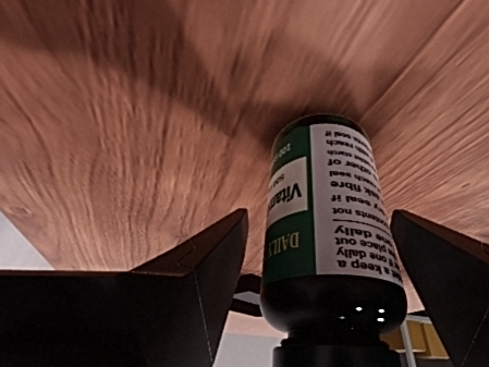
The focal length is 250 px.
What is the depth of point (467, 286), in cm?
6.8
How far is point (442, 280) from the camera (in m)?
0.077
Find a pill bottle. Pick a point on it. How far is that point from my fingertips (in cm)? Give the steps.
Where the fingertips would meet: pixel (320, 220), depth ~ 11.1 cm
Pill bottle: pixel (326, 283), depth ~ 6.8 cm
Forward = object depth - fingertip depth = 6.8 - 11.1 = -4.3 cm
Right of the fingertips ~ -0.5 cm
Down from the fingertips ~ 1.3 cm
Total distance = sqrt(forward**2 + right**2 + down**2) = sqrt((-4.3)**2 + (-0.5)**2 + 1.3**2) = 4.5 cm
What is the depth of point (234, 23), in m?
0.086
